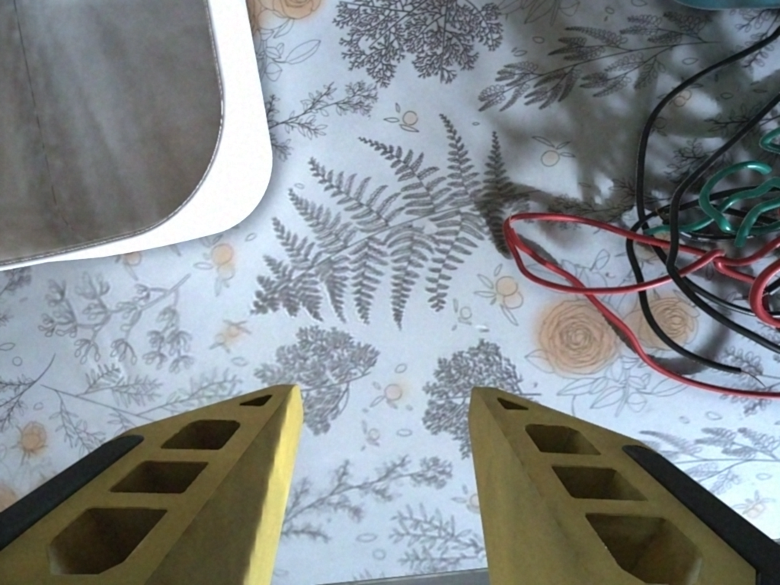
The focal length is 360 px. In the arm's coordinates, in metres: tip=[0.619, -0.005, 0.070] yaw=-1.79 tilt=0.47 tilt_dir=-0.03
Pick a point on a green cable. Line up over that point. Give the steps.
Green cable: pixel (727, 171)
Spot straight below the gripper: (408, 339)
Gap right in the picture ≈ 0.133 m
Gap up in the picture ≈ 0.079 m
Picture right, in the arm's axes = (cos(yaw), sin(yaw)) = (cos(-1.79), sin(-1.79)) = (-0.217, -0.976)
Picture up, in the arm's axes = (-sin(yaw), cos(yaw)) = (0.976, -0.217)
Move = gap right * picture right + gap up * picture up = 0.133 * (-0.217, -0.976) + 0.079 * (0.976, -0.217) = (0.048, -0.147) m
Target = tip + move = (0.619, -0.005) + (0.048, -0.147) = (0.667, -0.152) m
Distance to move = sqrt(0.048^2 + (-0.147)^2) = 0.155 m
Lined up already (within 0.02 m)? 0.155 >= 0.02, so no
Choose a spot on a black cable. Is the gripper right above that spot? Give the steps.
Black cable: pixel (771, 104)
Spot straight below the gripper: (408, 339)
Gap right in the picture ≈ 0.164 m
Gap up in the picture ≈ 0.113 m
Picture right, in the arm's axes = (cos(yaw), sin(yaw)) = (cos(-1.79), sin(-1.79)) = (-0.217, -0.976)
Picture up, in the arm's axes = (-sin(yaw), cos(yaw)) = (0.976, -0.217)
Move = gap right * picture right + gap up * picture up = 0.164 * (-0.217, -0.976) + 0.113 * (0.976, -0.217) = (0.075, -0.185) m
Target = tip + move = (0.619, -0.005) + (0.075, -0.185) = (0.694, -0.190) m
Distance to move = sqrt(0.075^2 + (-0.185)^2) = 0.200 m
Lined up (within 0.02 m)? 0.200 >= 0.02, so no
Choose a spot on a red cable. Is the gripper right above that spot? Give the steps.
Red cable: pixel (764, 276)
Spot straight below the gripper: (408, 339)
Gap right in the picture ≈ 0.129 m
Gap up in the picture ≈ 0.035 m
Picture right, in the arm's axes = (cos(yaw), sin(yaw)) = (cos(-1.79), sin(-1.79)) = (-0.217, -0.976)
Picture up, in the arm's axes = (-sin(yaw), cos(yaw)) = (0.976, -0.217)
Move = gap right * picture right + gap up * picture up = 0.129 * (-0.217, -0.976) + 0.035 * (0.976, -0.217) = (0.006, -0.133) m
Target = tip + move = (0.619, -0.005) + (0.006, -0.133) = (0.625, -0.138) m
Distance to move = sqrt(0.006^2 + (-0.133)^2) = 0.133 m
Lined up (within 0.02 m)? 0.133 >= 0.02, so no
